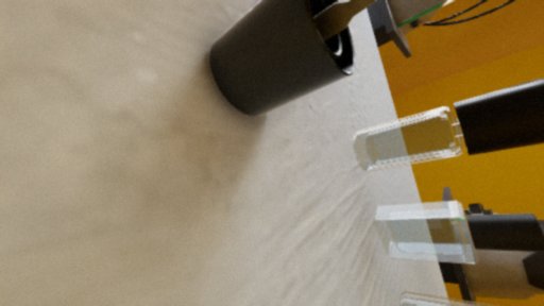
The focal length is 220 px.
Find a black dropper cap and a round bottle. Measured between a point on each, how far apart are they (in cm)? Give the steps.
Black dropper cap: pixel (310, 58), depth ≈ 5.7 cm
Round bottle: pixel (428, 145), depth ≈ 13.0 cm
Offset in the image plane ≈ 8.3 cm
Depth offset = 13.0 - 5.7 = 7.3 cm
Straight-line distance = √(offset in the image plane² + depth offset²) = √(8.3² + 7.3²) = 11.1 cm
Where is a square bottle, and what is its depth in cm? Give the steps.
Pixel: (415, 240)
Edge pixels: (422, 203), (426, 261)
Size in the image = √((426 - 422)² + (261 - 203)²) = 58 px
True size ≈ 3.9 cm
Distance from the camera = focal length · true size / size in the image = 220 · 3.9 / 58 = 14.8 cm
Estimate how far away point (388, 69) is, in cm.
151.5
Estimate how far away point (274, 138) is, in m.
0.094
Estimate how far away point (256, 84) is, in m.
0.068
